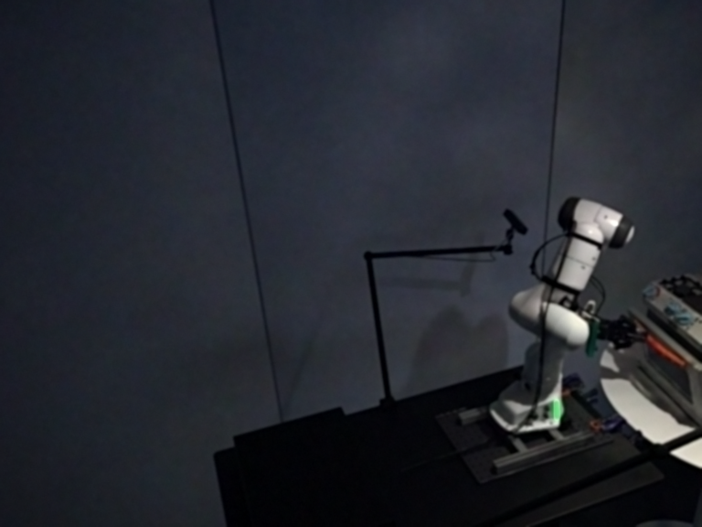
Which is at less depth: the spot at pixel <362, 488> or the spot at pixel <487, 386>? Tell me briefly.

The spot at pixel <362, 488>, by the look of it.

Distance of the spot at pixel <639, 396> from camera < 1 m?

No

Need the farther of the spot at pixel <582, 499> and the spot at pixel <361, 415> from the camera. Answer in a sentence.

It's the spot at pixel <361, 415>.

